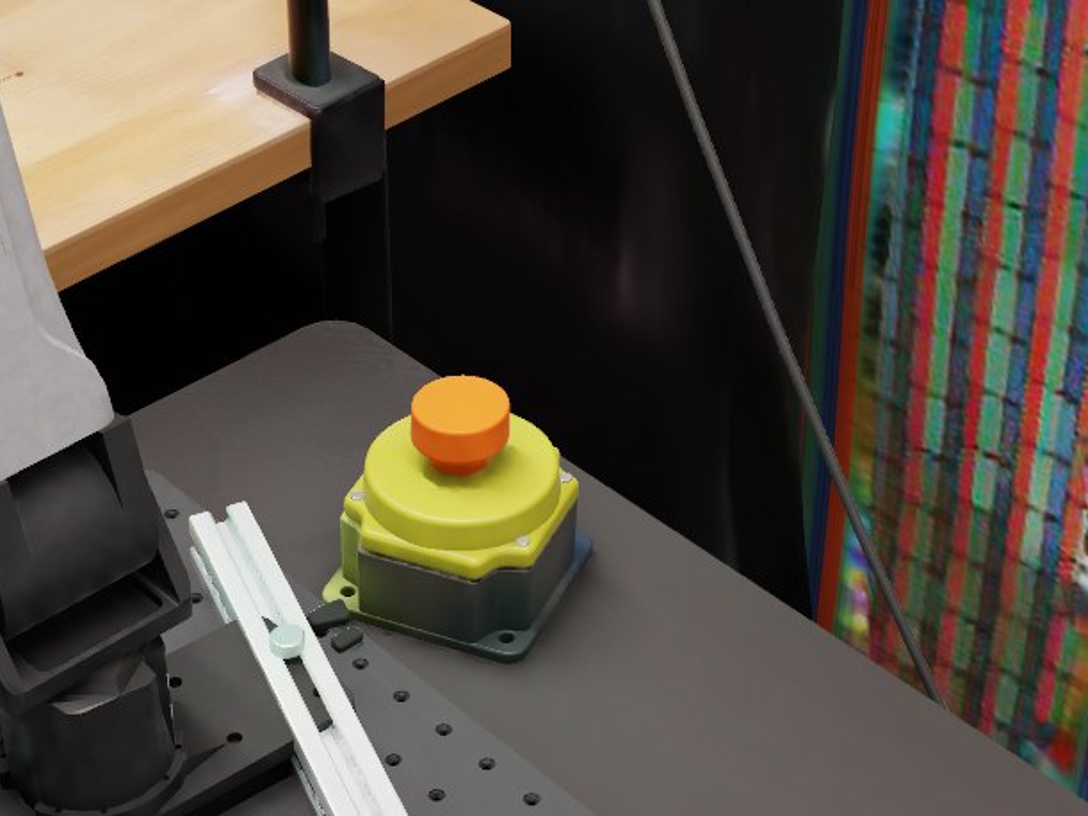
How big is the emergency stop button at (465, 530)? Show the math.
Real size ~ 10.0 cm
Endpoints: (412, 637), (522, 418)
Size in pixels = sqrt((522 - 412)**2 + (637 - 418)**2) = 245 px
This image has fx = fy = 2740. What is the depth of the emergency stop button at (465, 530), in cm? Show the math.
Depth = focal length * real size / size in pixels = 2740 * 10.0 / 245 = 111.8 cm
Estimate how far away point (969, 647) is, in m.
1.813
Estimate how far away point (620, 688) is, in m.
1.092
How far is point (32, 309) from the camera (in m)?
0.906
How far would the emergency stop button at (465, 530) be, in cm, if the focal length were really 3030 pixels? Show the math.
Depth = focal length * real size / size in pixels = 3030 * 10.0 / 245 = 123.7 cm
